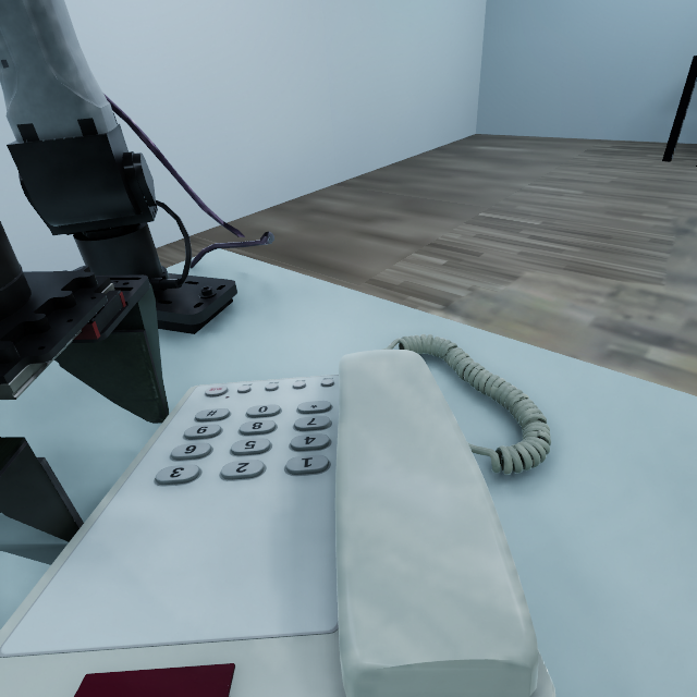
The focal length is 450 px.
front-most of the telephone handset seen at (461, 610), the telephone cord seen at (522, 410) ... the telephone handset
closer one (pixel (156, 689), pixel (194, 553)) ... pixel (156, 689)
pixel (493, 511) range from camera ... 12.7 centimeters
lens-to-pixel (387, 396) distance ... 18.0 centimeters
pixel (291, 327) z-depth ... 39.4 centimeters
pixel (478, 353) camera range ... 34.2 centimeters
